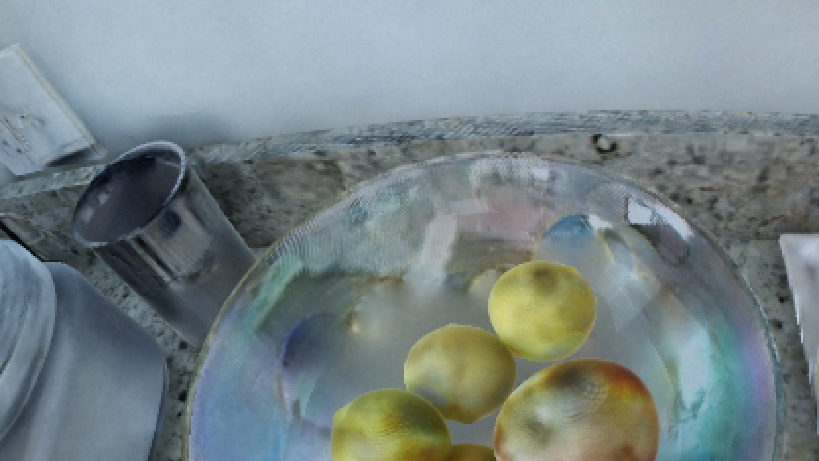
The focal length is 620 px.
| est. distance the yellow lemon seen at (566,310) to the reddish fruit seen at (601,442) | 7.5 cm. |
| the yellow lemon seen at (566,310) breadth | 5.8 cm. |
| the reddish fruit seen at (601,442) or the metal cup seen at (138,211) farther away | The metal cup. |
